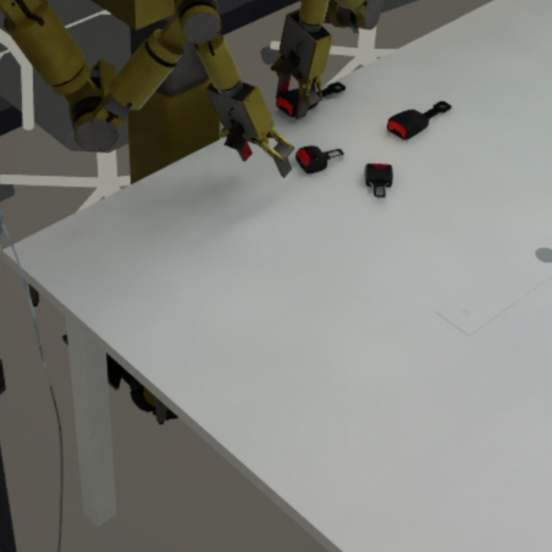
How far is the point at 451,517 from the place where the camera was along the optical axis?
1.780 meters

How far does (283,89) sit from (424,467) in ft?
2.964

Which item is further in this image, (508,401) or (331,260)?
(331,260)

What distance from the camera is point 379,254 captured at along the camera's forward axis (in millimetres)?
2173

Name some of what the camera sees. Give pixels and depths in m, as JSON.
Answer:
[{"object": "black seat belt buckle", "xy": [402, 125], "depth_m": 2.396}]

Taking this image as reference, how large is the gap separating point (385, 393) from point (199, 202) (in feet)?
1.768

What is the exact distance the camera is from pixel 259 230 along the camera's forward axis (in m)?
2.206

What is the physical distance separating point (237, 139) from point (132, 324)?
362mm

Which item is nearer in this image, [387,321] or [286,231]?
[387,321]

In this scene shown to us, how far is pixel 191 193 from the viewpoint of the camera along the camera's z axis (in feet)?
7.452

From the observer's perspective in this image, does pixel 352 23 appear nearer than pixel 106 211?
No

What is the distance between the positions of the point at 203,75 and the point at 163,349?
0.664 metres

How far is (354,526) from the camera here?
1.761 m

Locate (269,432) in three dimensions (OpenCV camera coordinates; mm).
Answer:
(-10, 232, 1875)

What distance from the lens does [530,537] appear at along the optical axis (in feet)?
5.775

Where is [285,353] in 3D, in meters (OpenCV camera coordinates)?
(0.014, 0.122, 1.993)

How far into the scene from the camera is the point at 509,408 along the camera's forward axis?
1.930 m

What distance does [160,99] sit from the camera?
7.836ft
